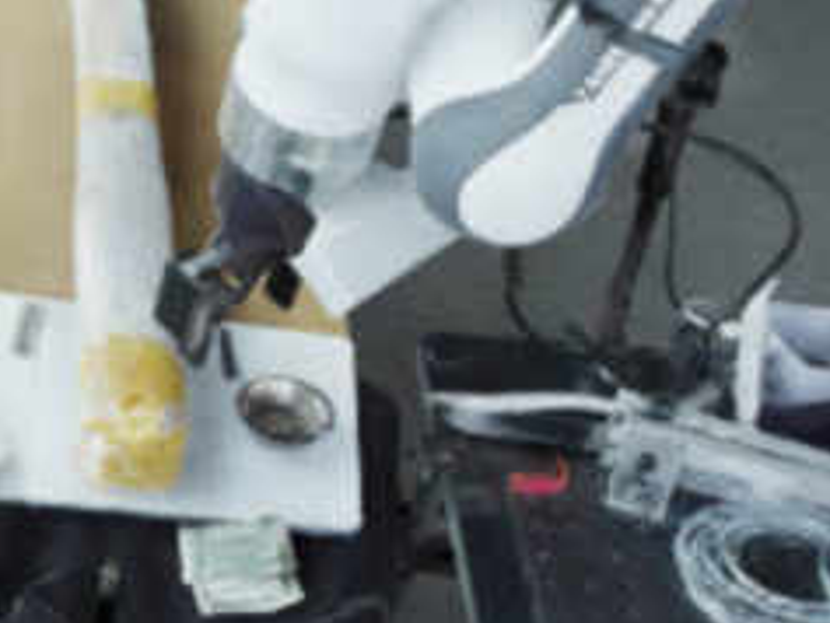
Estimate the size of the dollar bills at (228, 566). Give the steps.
Actual size ~ 7.0 cm
Opposite edges: (182, 573), (293, 557)
Size in the image = sqrt((293 - 182)**2 + (573 - 557)**2) = 112 px
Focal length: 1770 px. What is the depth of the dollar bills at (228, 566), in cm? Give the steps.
Depth = focal length * actual size / size in the image = 1770 * 7.0 / 112 = 110.6 cm
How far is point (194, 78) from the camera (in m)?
1.532
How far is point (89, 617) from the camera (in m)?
1.063
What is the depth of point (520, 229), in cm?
89.5
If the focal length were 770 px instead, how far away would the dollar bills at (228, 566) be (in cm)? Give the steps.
Depth = focal length * actual size / size in the image = 770 * 7.0 / 112 = 48.1 cm
